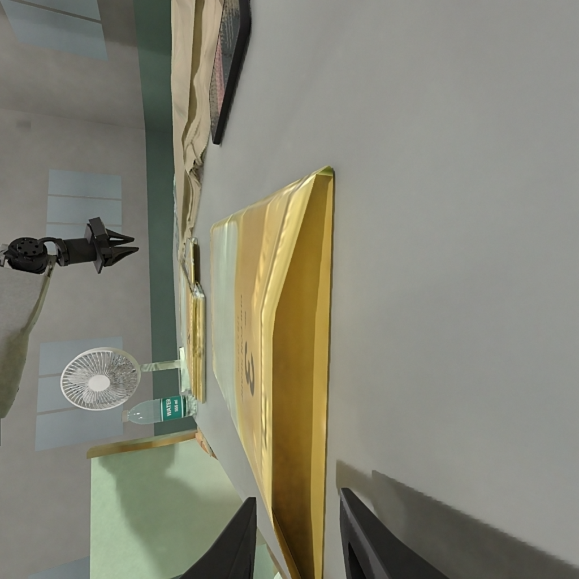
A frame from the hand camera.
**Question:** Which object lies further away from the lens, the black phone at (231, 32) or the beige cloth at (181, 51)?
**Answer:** My answer is the beige cloth.

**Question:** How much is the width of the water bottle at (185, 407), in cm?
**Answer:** 6.3 cm, roughly.

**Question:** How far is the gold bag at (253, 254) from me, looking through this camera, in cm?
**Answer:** Somewhere near 21.1 cm.

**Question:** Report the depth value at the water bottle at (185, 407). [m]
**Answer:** Estimated at 0.868 m.

